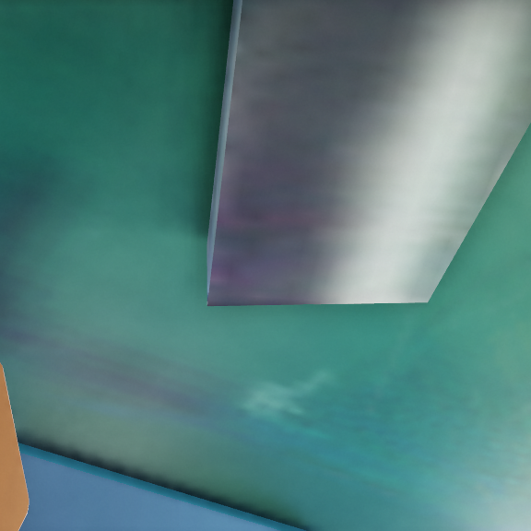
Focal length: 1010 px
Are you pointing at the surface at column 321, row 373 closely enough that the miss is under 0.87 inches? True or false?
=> False.
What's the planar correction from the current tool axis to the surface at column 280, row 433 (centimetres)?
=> left: 1.8 and down: 5.5
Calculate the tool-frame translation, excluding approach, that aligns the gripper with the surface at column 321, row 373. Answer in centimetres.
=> left: 1.1 and down: 4.1
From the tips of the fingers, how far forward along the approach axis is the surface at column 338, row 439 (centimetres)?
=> 8.3
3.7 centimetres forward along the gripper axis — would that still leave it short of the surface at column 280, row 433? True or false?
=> True.
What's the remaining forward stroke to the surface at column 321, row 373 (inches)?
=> 3.0
